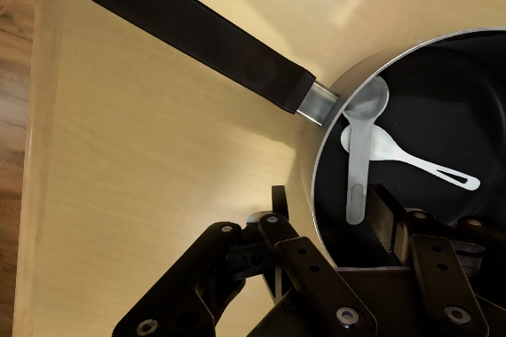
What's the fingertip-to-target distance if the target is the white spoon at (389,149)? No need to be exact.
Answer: 14 cm.
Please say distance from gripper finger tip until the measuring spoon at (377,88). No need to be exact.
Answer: 14 cm.
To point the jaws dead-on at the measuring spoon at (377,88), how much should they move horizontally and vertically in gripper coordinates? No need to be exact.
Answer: Right: 6 cm, up: 5 cm.
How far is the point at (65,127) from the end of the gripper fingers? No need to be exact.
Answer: 25 cm.
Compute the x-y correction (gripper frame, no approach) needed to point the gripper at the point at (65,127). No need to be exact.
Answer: Left: 22 cm, up: 2 cm.
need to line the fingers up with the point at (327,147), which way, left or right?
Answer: Right.
